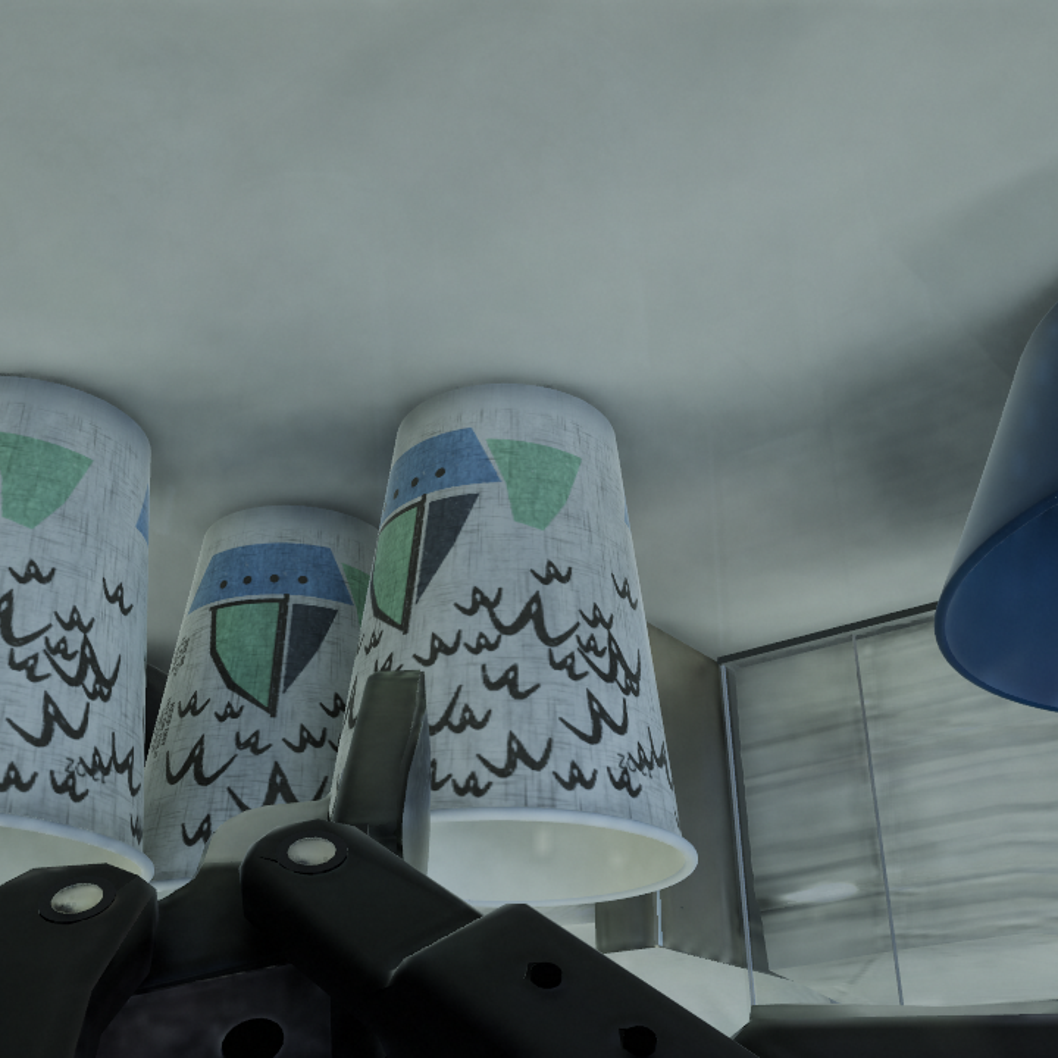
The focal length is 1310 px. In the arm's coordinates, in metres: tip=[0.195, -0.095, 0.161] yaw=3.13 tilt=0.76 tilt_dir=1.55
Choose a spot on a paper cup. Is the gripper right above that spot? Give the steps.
Paper cup: at (34, 704)
Spot straight below the gripper: (706, 18)
Gap right in the image ≈ -0.138 m
Gap up in the image ≈ -0.109 m
Image right, in the arm's axes = (cos(yaw), sin(yaw)) = (cos(3.13), sin(3.13)) = (-1.000, 0.012)
Image up, in the arm's axes = (-sin(yaw), cos(yaw)) = (-0.012, -1.000)
Move = gap right × image right + gap up × image up = -0.138 × (-1.000, 0.012) + (-0.109) × (-0.012, -1.000) = (0.139, 0.107) m
Target = tip + move = (0.195, -0.095) + (0.139, 0.107) = (0.334, 0.012) m
Length of the move = √(0.139² + 0.107²) = 0.175 m
Lined up (within 0.02 m)? 0.175 ≥ 0.02, so no
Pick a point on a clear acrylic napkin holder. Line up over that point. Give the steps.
Clear acrylic napkin holder: at (789, 810)
Spot straight below the gripper: (706, 18)
Gap right in the image ≈ 0.060 m
Gap up in the image ≈ -0.284 m
Image right, in the arm's axes = (cos(yaw), sin(yaw)) = (cos(3.13), sin(3.13)) = (-1.000, 0.012)
Image up, in the arm's axes = (-sin(yaw), cos(yaw)) = (-0.012, -1.000)
Move = gap right × image right + gap up × image up = 0.060 × (-1.000, 0.012) + (-0.284) × (-0.012, -1.000) = (-0.057, 0.285) m
Target = tip + move = (0.195, -0.095) + (-0.057, 0.285) = (0.138, 0.190) m
Length of the move = √((-0.057)² + 0.285²) = 0.291 m
Lined up before moving (within 0.02 m)? 0.291 ≥ 0.02, so no
